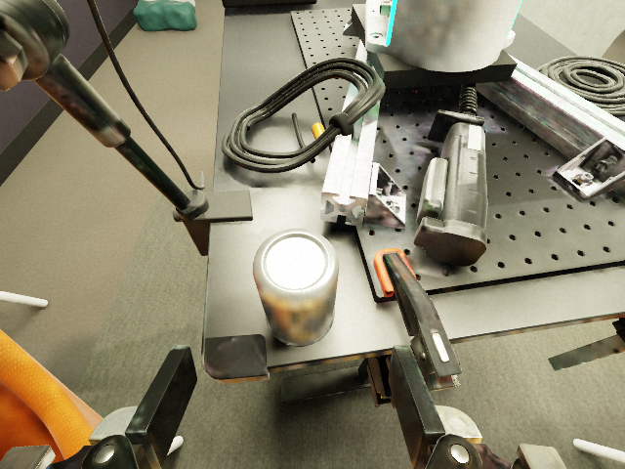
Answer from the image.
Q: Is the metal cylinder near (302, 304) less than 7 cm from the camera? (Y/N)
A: N
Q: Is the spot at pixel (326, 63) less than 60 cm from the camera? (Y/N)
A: Y
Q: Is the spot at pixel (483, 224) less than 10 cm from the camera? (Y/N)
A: N
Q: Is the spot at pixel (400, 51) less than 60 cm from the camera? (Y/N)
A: Y
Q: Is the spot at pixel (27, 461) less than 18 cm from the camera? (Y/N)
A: Y
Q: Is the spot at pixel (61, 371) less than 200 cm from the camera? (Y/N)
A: Y
